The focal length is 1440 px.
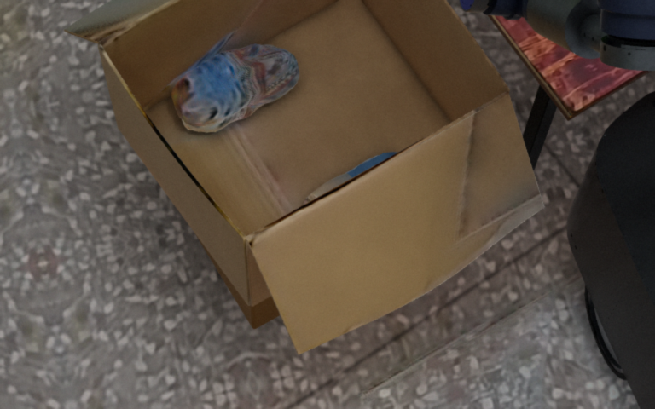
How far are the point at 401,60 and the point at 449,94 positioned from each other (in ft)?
0.498

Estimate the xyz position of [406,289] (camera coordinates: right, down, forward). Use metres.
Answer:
(0.125, 0.135, 2.293)

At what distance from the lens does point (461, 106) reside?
8.246ft

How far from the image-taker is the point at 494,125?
7.546ft

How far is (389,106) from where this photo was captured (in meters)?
2.608

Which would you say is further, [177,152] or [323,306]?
[177,152]

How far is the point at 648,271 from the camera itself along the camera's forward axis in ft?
7.564

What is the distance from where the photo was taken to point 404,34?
2.586m

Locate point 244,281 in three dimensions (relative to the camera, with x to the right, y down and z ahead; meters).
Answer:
(-0.136, 0.126, 2.360)

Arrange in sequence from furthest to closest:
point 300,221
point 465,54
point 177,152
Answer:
1. point 177,152
2. point 465,54
3. point 300,221

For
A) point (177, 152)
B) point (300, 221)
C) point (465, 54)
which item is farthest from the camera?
point (177, 152)

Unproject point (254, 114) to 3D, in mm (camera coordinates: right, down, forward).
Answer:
(-131, -162, 2595)

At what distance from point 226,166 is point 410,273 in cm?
44.3

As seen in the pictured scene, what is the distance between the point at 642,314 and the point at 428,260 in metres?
0.366

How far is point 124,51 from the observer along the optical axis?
7.819 ft

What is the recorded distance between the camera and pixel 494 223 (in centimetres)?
233.7

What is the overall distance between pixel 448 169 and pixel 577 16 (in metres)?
0.598

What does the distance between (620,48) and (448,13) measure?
2.652ft

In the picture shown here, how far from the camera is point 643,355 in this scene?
240.3 cm

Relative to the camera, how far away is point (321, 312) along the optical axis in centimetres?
225.4

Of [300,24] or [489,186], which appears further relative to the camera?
[300,24]

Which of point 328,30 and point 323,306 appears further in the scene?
point 328,30

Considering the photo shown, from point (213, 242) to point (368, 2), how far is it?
580mm
